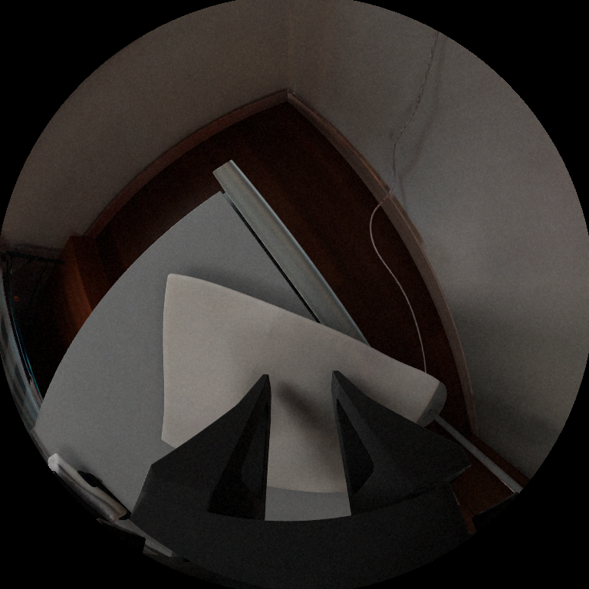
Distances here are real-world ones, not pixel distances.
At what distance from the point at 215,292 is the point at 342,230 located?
0.844 meters

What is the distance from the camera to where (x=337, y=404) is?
3.50 inches

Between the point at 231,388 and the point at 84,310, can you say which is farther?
the point at 84,310

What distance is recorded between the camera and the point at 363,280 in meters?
0.871

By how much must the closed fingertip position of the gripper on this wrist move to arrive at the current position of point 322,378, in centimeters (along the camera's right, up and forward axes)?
(1.2, -0.1, 0.6)

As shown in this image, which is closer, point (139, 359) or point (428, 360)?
point (139, 359)

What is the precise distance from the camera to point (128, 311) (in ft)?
0.424

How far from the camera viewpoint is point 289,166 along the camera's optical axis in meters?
0.839

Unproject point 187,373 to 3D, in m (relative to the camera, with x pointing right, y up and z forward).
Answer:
(-0.067, -0.050, 0.112)

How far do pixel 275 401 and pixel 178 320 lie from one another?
0.075m

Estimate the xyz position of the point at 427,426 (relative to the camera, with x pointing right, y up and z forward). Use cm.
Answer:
(83.5, -82.6, 92.4)

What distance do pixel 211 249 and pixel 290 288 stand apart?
6.0 cm

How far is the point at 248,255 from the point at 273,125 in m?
1.107

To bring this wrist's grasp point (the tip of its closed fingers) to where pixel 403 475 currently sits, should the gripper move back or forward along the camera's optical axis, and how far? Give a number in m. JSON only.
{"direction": "back", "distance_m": 0.075}

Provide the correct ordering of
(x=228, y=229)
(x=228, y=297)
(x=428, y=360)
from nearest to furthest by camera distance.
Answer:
(x=228, y=297)
(x=228, y=229)
(x=428, y=360)

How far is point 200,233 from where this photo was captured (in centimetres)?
12.9

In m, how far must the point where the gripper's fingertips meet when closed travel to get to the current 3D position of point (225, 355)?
0.044

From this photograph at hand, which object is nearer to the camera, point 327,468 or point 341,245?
point 327,468

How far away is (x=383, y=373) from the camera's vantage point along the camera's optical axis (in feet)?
0.358

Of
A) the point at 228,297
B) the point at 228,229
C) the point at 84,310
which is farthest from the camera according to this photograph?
the point at 84,310

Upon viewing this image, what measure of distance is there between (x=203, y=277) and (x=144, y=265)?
0.054 metres

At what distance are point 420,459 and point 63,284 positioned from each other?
4.638 feet

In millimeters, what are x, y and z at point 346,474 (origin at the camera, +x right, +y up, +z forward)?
(23, -82, 67)

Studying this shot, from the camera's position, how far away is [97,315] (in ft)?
0.420

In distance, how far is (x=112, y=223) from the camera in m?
0.814

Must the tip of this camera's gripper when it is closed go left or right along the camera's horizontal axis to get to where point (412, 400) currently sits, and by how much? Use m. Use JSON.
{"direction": "right", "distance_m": 0.076}

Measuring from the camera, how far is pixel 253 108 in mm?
771
